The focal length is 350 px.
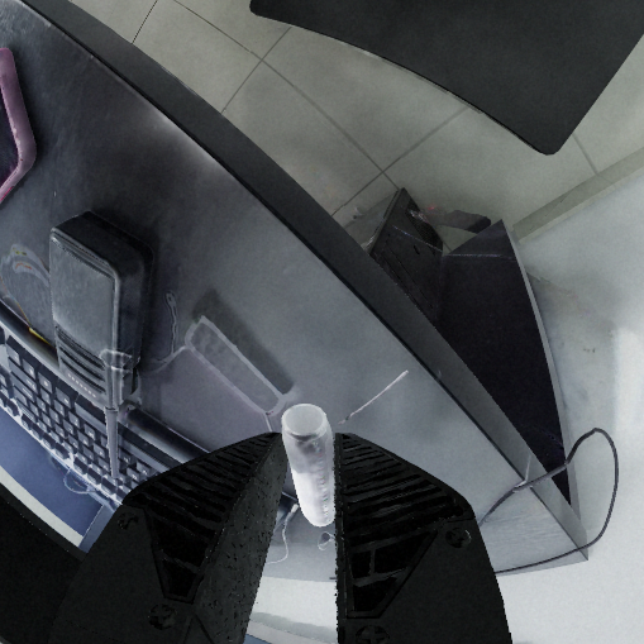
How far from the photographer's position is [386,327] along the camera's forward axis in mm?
130

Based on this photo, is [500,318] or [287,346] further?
[500,318]

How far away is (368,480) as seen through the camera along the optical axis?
71 millimetres

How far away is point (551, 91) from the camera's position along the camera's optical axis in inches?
15.24

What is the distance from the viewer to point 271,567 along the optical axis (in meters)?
0.436

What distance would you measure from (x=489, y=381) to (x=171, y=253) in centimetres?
40.9

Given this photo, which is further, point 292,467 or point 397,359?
point 397,359

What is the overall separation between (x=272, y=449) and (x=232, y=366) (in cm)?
9.2

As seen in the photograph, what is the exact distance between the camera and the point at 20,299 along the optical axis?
0.736 feet

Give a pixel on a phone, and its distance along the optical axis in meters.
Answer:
[0,170], 0.130 meters

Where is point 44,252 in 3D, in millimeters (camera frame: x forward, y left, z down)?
(177, 176, -50)

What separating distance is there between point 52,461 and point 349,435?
811mm

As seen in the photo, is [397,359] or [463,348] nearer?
[397,359]

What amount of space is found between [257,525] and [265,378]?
0.337 feet

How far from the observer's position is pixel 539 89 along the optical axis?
0.393m

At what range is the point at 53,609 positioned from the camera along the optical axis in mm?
366

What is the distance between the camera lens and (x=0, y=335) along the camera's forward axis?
238 mm

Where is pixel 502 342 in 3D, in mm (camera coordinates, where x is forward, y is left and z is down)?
(456, -255, 24)
